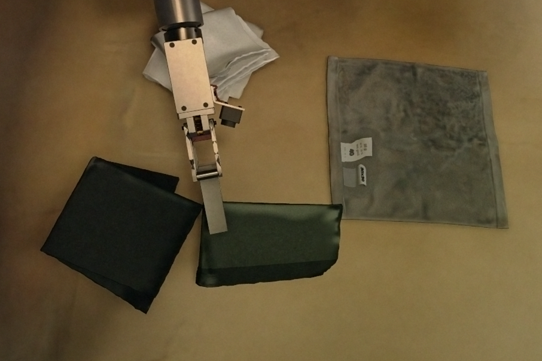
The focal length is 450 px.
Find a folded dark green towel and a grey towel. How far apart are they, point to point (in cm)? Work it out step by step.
Folded dark green towel: pixel (267, 236), depth ≈ 53.0 cm
Grey towel: pixel (395, 123), depth ≈ 77.9 cm
Offset in the image plane ≈ 26.5 cm
Depth offset = 77.9 − 53.0 = 24.9 cm
Total distance = √(offset in the image plane² + depth offset²) = √(26.5² + 24.9²) = 36.4 cm
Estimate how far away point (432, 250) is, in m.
0.720
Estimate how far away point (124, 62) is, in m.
0.753
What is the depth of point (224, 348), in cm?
63.7
